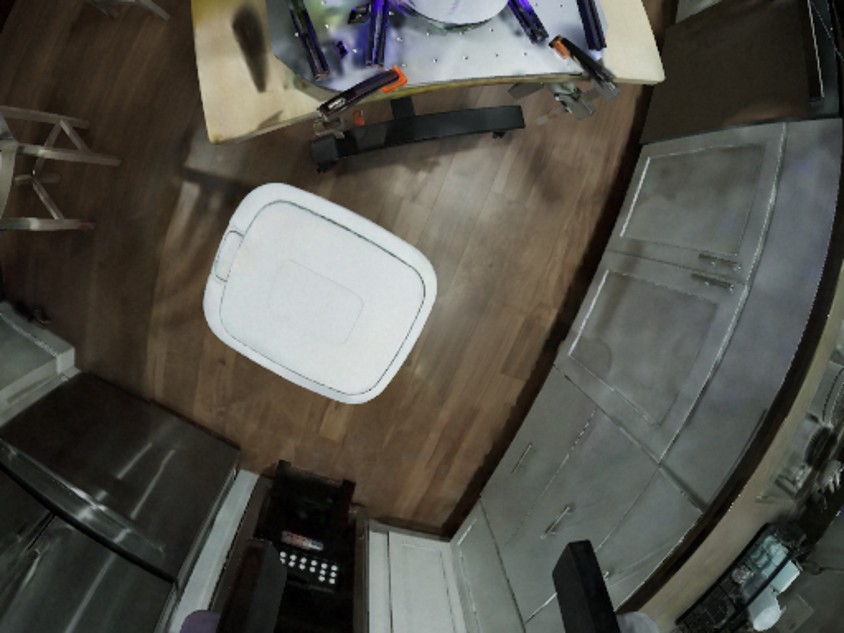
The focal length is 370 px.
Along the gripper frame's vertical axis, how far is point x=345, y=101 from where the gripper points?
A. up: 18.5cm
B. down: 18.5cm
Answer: A
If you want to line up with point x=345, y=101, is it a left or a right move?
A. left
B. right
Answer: A
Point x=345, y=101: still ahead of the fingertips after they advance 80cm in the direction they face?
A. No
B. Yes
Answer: A
